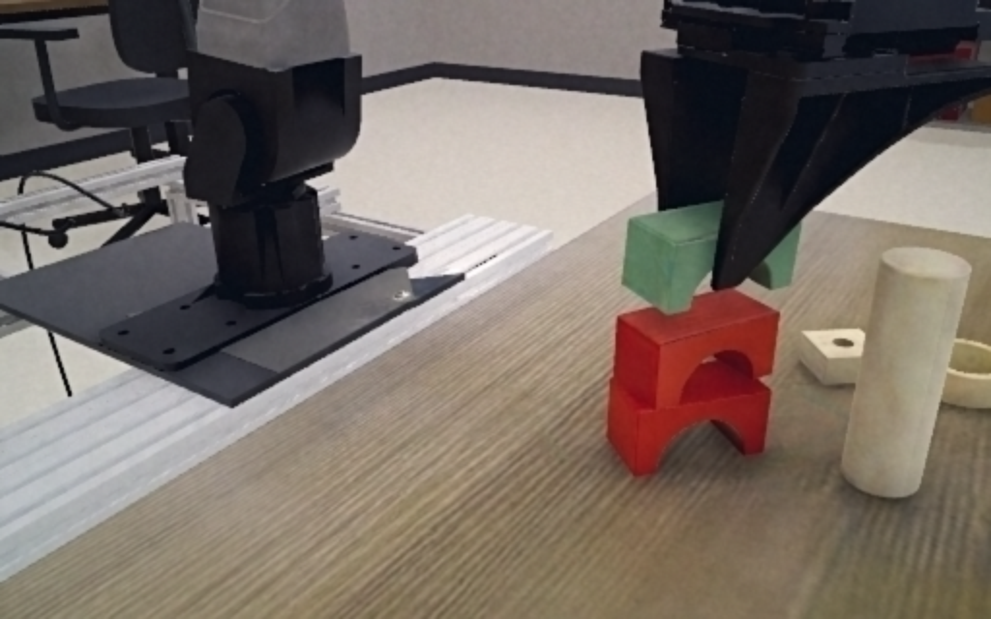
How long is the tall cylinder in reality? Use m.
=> approx. 0.095 meters
